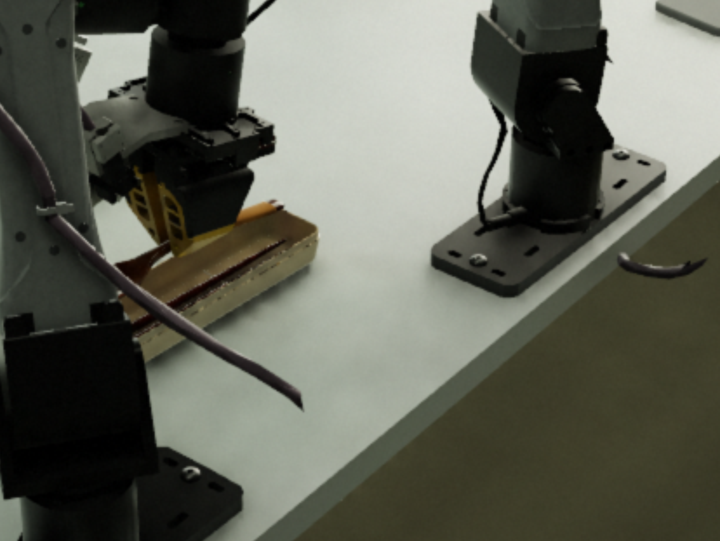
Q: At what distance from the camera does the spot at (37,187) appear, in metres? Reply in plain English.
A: 1.03 m or so.
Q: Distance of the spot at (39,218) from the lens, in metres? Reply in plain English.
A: Around 1.05 m.
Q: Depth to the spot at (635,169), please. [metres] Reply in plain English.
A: Close to 1.48 m.
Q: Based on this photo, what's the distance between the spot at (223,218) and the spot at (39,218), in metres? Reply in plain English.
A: Straight line: 0.26 m.
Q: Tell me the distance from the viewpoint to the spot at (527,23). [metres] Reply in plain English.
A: The depth is 1.32 m.
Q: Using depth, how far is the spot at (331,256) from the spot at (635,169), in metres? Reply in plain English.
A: approx 0.24 m
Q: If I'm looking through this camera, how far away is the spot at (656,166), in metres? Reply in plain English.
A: The camera is 1.49 m from the spot at (656,166).
